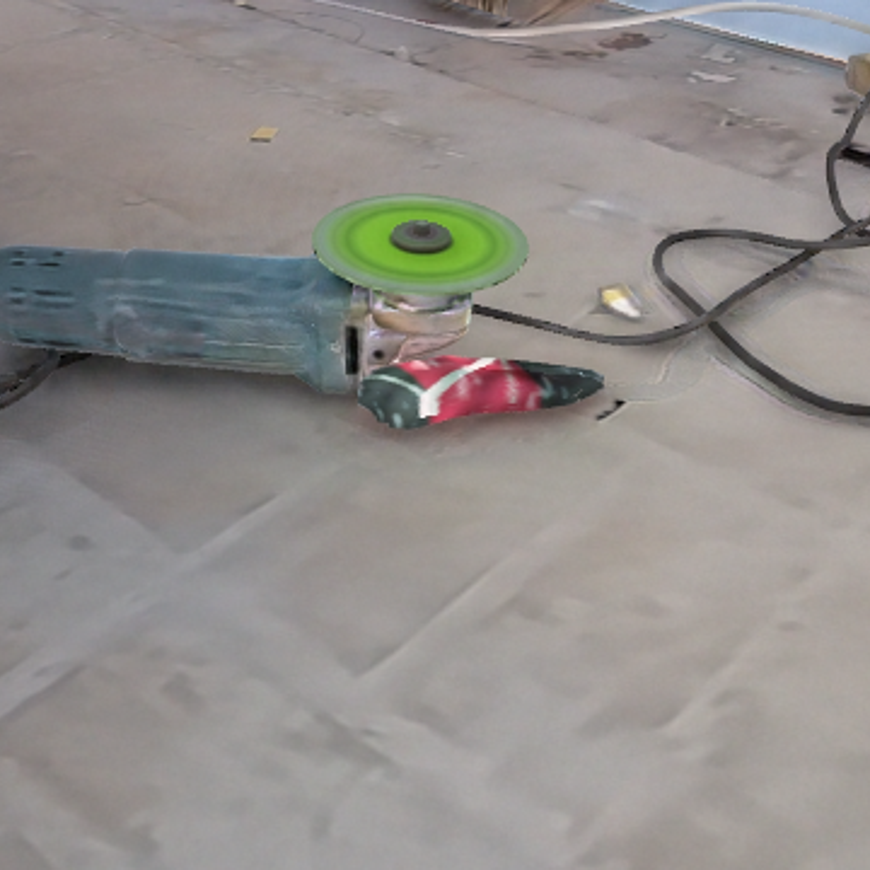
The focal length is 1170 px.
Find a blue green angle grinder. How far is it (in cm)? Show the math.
Position in the image: (380, 296)
Edge pixels: (5, 343), (514, 274)
Span in pixels = √((514 − 5)² + (343 − 274)²) = 514 px
Physical span ≈ 27.2 cm
Distance from the camera = focal length × physical span / span in pixels = 1170 × 27.2 / 514 = 61.9 cm
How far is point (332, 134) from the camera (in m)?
0.907
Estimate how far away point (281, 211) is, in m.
0.793
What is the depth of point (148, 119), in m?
0.914
